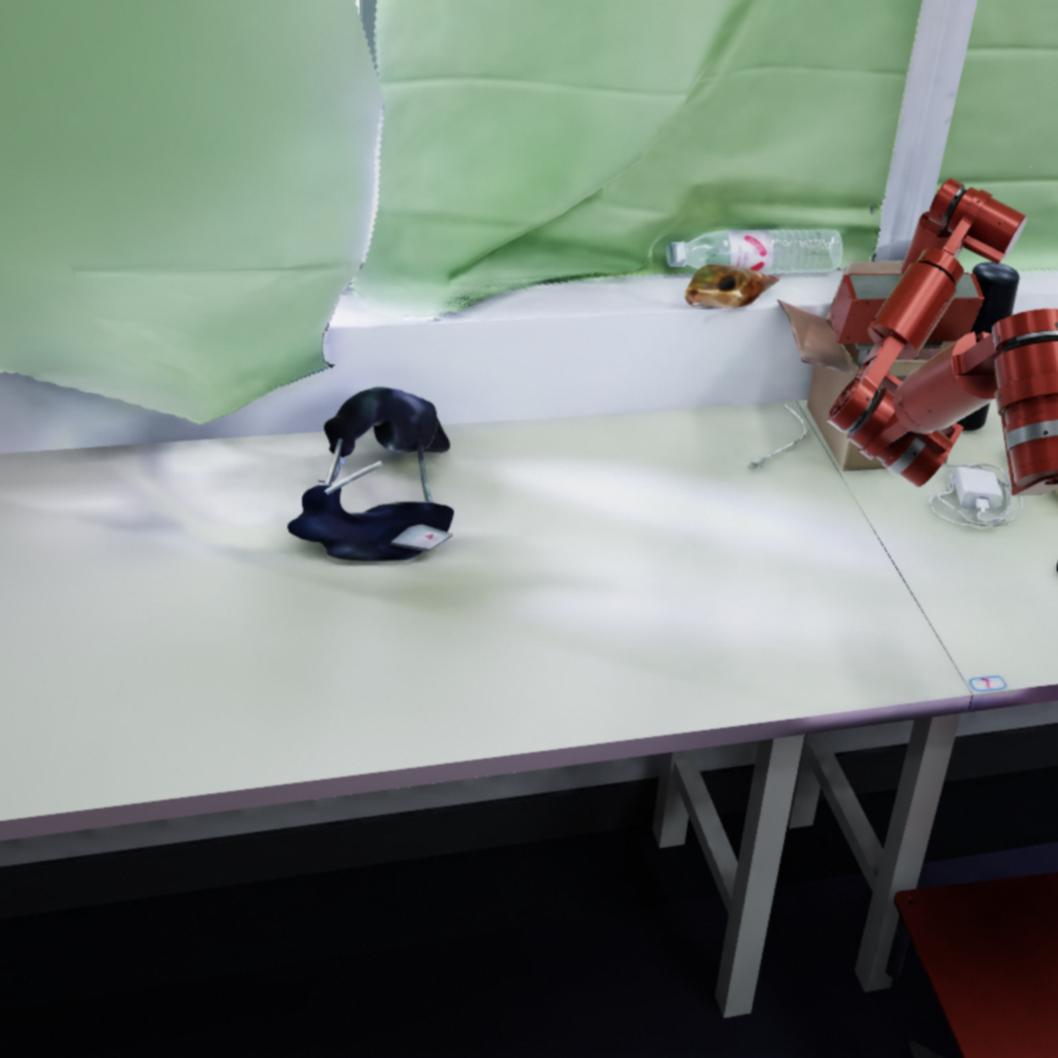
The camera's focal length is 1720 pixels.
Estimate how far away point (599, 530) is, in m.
1.98
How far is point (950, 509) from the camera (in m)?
2.09
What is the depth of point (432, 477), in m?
2.03
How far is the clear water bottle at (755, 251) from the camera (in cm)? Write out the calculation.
Physical span ≈ 20.9 cm
Edge pixels: (684, 251), (842, 251)
Apparent span = 842 - 684 = 158 px
Depth = focal length · physical span / apparent span = 1720 · 20.9 / 158 = 227.5 cm
